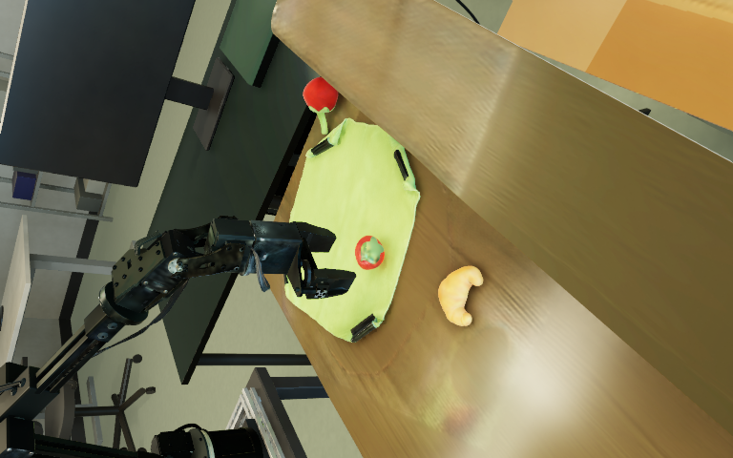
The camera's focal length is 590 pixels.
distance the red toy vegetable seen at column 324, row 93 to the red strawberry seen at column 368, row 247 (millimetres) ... 267
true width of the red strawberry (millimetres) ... 37
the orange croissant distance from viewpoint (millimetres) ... 618
